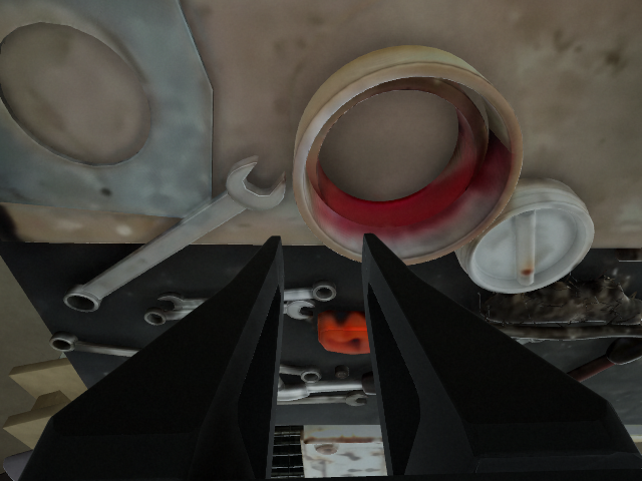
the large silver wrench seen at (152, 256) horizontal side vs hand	Left.
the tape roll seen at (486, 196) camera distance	0.16 meters.
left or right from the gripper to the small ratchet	Left.
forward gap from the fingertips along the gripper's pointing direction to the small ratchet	0.08 meters.
